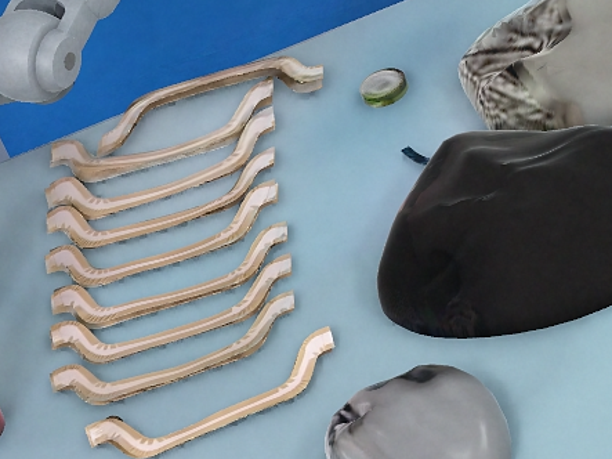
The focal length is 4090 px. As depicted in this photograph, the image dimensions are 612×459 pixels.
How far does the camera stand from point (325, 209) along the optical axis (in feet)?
14.442

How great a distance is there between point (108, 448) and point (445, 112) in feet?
1.841

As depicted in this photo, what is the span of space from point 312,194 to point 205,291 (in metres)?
0.177

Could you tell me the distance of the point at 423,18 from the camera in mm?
4615

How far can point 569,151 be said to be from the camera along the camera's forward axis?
4232 mm

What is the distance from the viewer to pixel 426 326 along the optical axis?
4174 mm

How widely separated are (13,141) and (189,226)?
1.626 metres

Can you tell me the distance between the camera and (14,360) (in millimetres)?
4379

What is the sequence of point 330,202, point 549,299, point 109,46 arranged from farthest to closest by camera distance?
point 109,46 → point 330,202 → point 549,299

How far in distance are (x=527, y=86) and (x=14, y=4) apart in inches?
22.23

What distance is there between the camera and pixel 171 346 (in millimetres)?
4307

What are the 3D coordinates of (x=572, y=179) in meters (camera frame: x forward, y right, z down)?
(4.185, 0.272, -0.051)

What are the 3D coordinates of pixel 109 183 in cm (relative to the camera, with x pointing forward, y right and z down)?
(457.2, -21.9, -5.2)

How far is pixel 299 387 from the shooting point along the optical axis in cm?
417.1

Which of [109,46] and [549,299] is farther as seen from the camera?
[109,46]

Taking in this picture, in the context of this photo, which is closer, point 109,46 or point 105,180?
point 105,180

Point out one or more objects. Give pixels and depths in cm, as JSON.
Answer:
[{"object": "handle", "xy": [78, 383], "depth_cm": 429.3}, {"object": "black cloth", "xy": [531, 201], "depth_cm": 417.7}]

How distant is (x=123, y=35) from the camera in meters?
6.172
